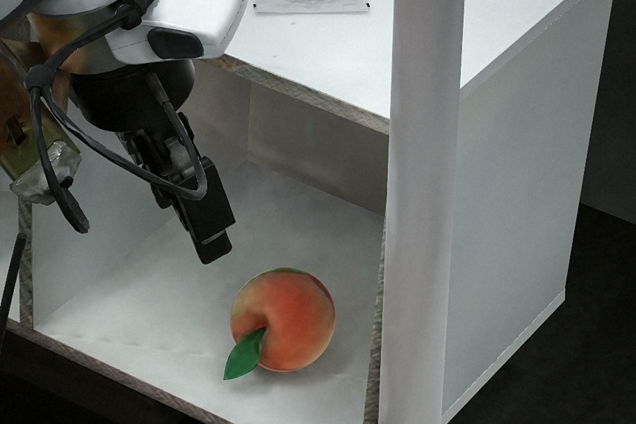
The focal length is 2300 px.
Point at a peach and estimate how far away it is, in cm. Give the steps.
Pixel: (298, 333)
Opposite edges: (277, 371), (288, 267)
Size in the image = √((288 - 277)² + (371 - 267)²) = 105 px
Real size ≈ 7.6 cm
Distance = focal length · real size / size in the image = 2300 · 7.6 / 105 = 166.5 cm
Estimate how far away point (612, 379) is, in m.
2.545
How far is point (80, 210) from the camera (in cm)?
128.1
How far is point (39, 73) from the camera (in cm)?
122.4
